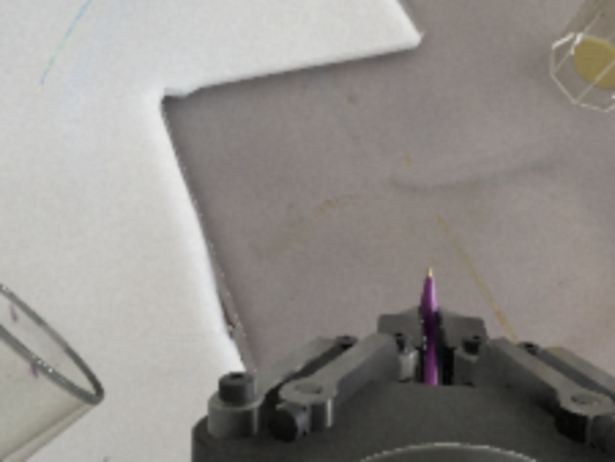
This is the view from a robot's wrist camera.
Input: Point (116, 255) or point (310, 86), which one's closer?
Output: Point (116, 255).
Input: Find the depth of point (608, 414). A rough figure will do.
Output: 5 inches.
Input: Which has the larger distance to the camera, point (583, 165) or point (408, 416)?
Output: Point (583, 165).
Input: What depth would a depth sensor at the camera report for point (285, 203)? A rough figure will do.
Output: 15 inches.
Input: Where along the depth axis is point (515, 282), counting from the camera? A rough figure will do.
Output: 15 inches.
